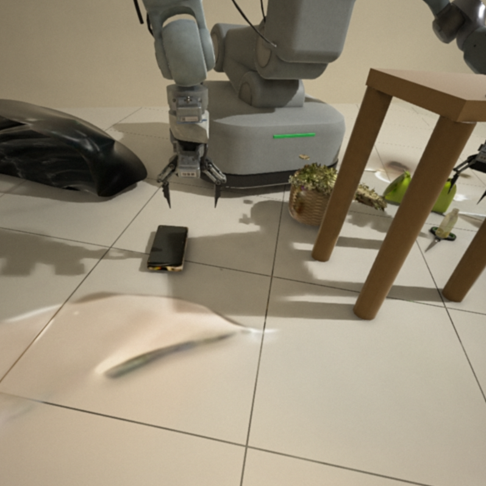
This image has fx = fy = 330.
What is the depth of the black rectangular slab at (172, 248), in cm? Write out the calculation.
Actual size: about 8.8 cm
Edge pixels: (152, 245), (185, 251)
Size in pixels = sqrt((185 - 152)^2 + (251 - 245)^2) = 34 px
Distance from the camera = focal length * actual size / size in pixels = 330 * 8.8 / 34 = 85.4 cm
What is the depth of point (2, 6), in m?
1.42
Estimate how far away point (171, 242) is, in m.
0.87
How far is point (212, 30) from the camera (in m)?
1.24
